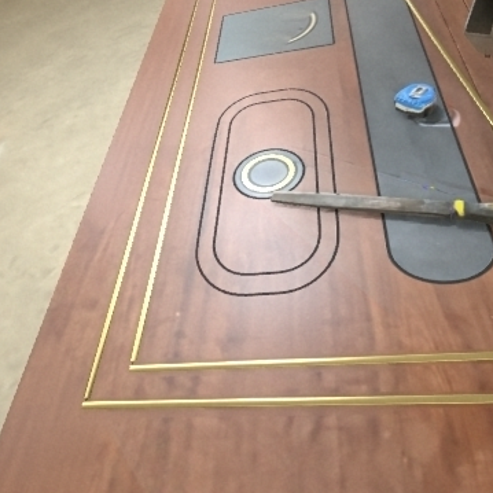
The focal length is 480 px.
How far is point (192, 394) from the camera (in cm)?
58.6
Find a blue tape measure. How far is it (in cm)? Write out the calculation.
Position in the image: (416, 99)
Edges: (394, 100), (436, 100)
Size in the image = 436 - 394 = 42 px
Actual size ~ 6.9 cm
Distance = focal length * actual size / size in the image = 480 * 6.9 / 42 = 78.9 cm
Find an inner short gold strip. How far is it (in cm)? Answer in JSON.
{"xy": [386, 357], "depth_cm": 56.2}
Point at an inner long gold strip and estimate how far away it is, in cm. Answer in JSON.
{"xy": [176, 168], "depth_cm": 88.3}
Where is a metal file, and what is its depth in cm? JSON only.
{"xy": [457, 212], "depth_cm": 65.7}
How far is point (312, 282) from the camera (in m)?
0.66
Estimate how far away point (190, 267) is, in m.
0.72
